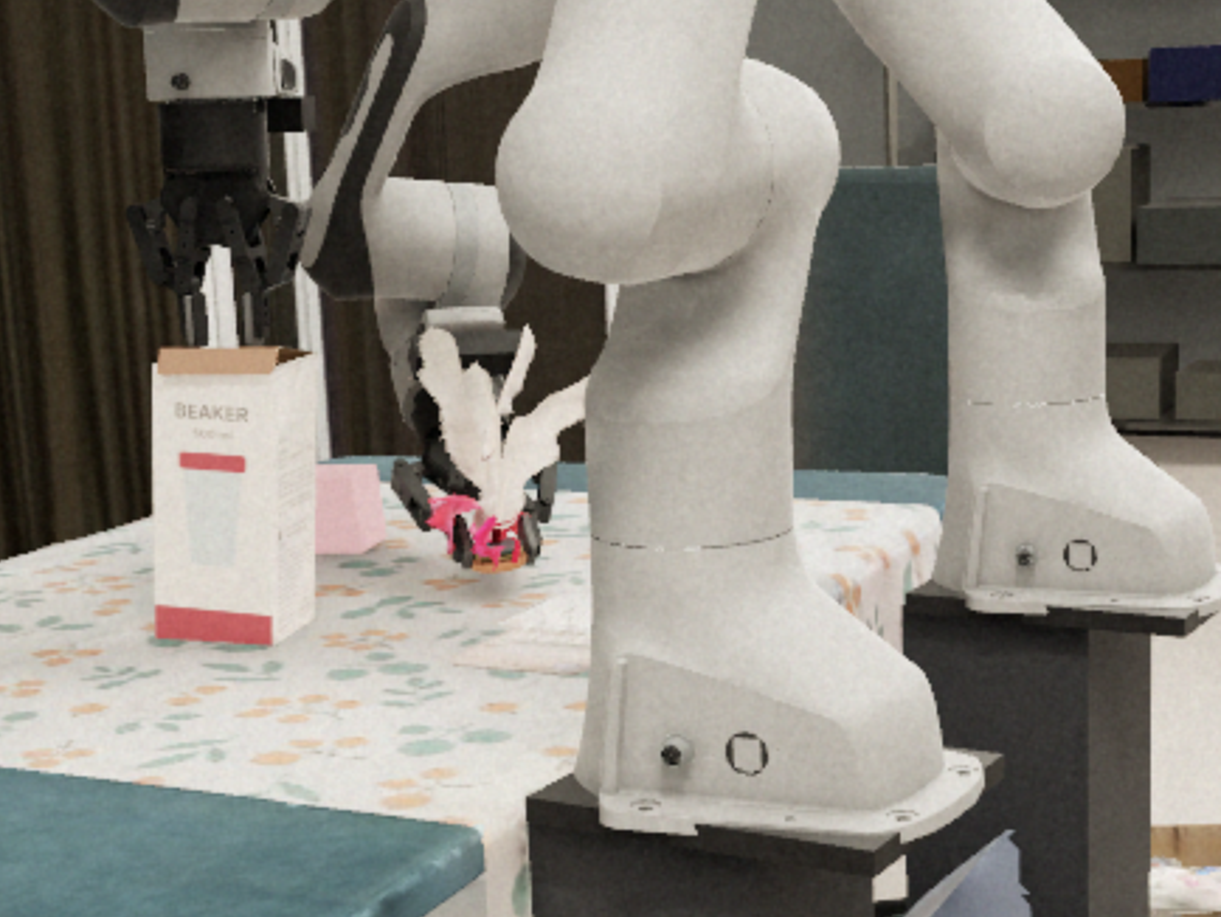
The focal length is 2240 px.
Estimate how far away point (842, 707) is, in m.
1.132
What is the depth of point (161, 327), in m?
2.425
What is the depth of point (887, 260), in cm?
269.1
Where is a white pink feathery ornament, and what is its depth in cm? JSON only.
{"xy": [496, 482], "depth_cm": 170.0}
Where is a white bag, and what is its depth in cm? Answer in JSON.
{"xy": [1168, 898], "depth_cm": 211.2}
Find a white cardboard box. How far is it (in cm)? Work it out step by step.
Location: (220, 558)
Edge pixels: (234, 348), (234, 644)
Apparent size = 644 - 348 = 296 px
True size: about 21.1 cm
Depth = focal length * true size / apparent size = 2240 * 21.1 / 296 = 159.7 cm
